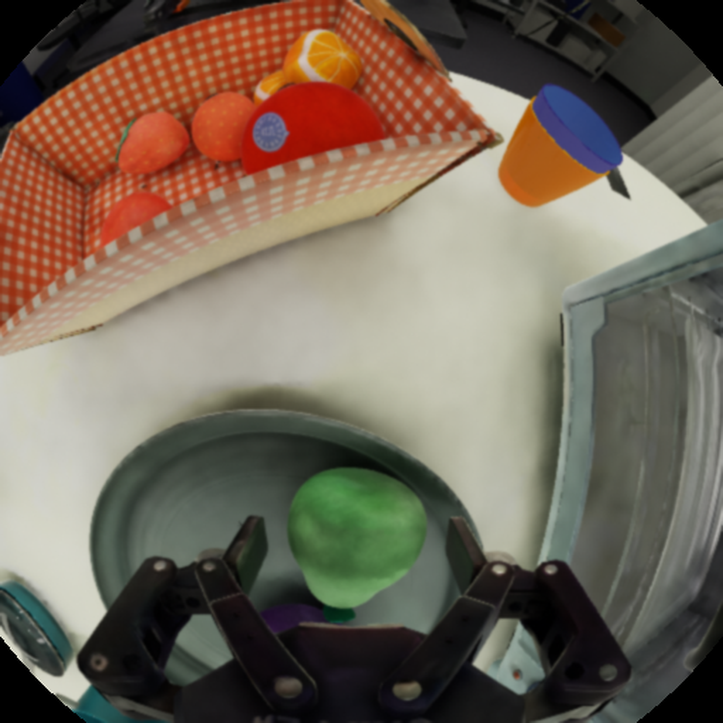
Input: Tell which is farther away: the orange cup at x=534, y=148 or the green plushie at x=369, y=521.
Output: orange cup
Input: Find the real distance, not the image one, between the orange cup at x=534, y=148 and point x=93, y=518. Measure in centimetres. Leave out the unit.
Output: 36.6
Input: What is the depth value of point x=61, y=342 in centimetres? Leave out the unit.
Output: 15.7
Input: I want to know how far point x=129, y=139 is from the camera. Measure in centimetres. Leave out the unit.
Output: 12.5
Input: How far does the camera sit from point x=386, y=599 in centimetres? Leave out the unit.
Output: 16.8
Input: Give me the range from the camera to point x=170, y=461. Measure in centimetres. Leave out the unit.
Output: 15.5
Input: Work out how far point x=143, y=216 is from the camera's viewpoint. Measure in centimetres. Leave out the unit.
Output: 12.0
